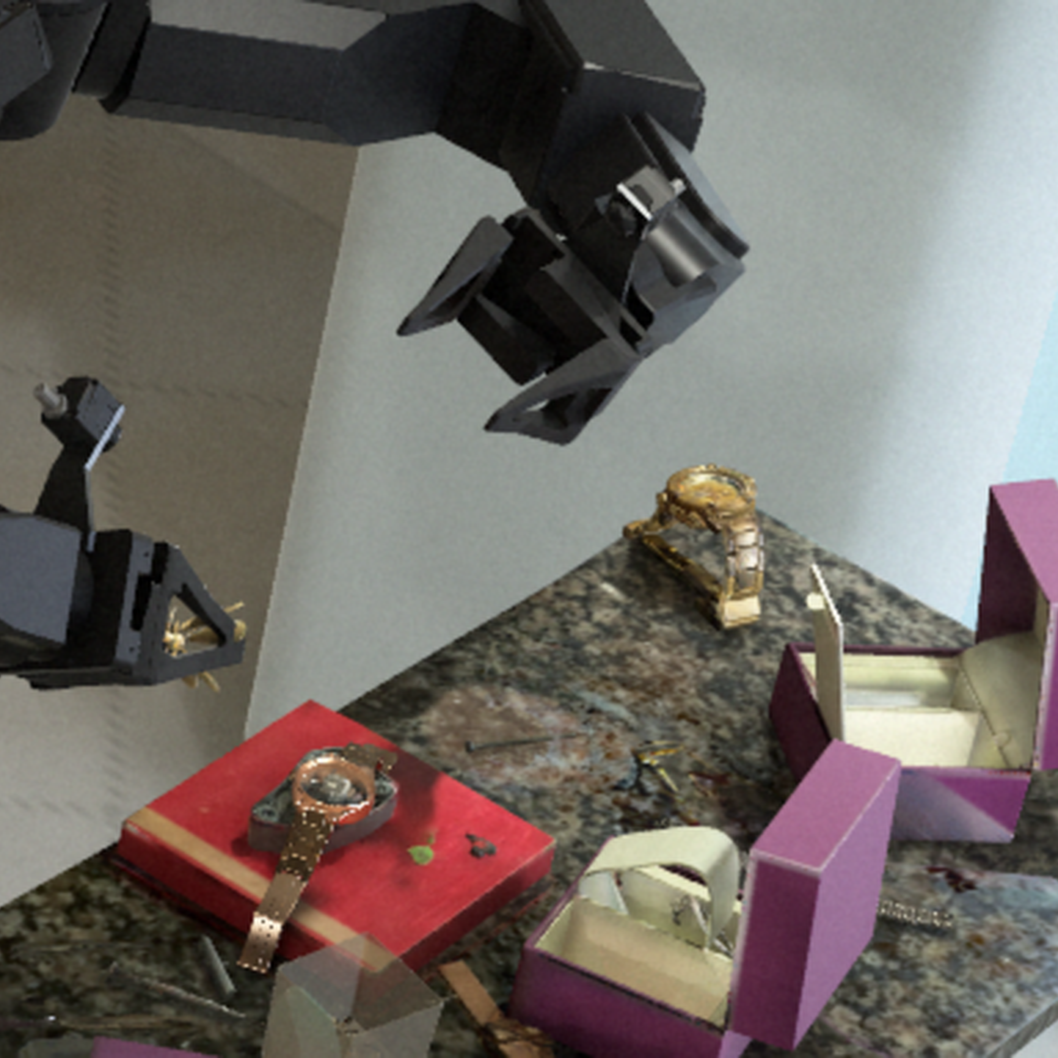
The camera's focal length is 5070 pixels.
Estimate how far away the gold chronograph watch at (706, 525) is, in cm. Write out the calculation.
True size ≈ 7.6 cm
Edge pixels: (667, 486), (763, 582)
Size in pixels = √((763 − 667)² + (582 − 486)²) = 136 px
Distance = focal length × true size / size in pixels = 5070 × 7.6 / 136 = 283.3 cm
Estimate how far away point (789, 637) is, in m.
2.825
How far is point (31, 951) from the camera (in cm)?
247.8
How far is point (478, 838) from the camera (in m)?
2.580
